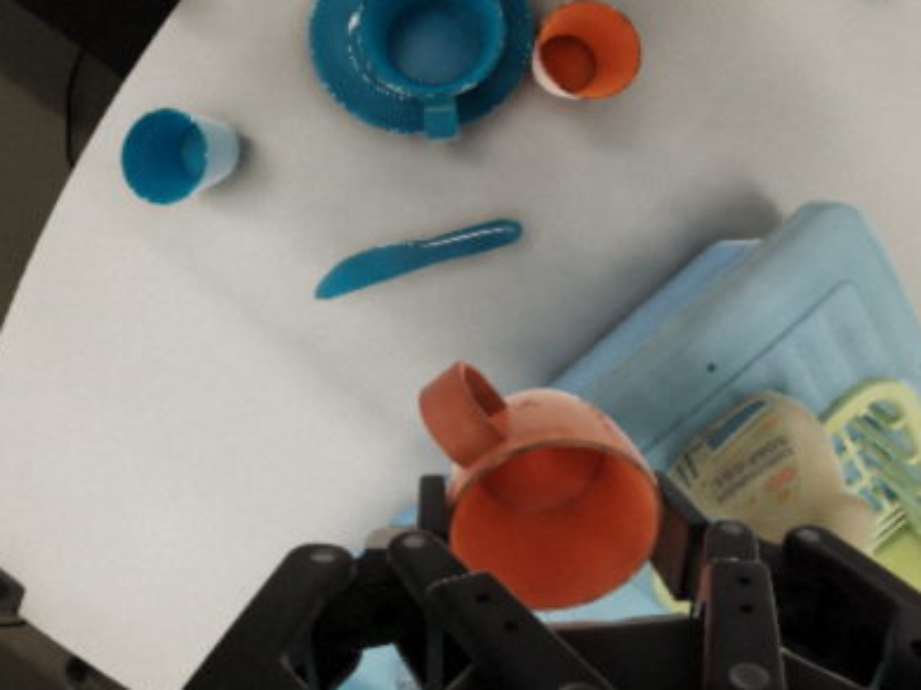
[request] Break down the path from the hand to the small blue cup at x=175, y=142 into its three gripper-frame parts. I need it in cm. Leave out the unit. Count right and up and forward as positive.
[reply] -15.4, +12.6, +12.0
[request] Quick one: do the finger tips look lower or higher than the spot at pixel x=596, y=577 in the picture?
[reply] higher
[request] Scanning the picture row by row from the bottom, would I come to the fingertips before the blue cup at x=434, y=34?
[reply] yes
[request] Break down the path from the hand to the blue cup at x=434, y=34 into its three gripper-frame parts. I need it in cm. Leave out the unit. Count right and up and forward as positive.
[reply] -3.1, +16.8, +11.3
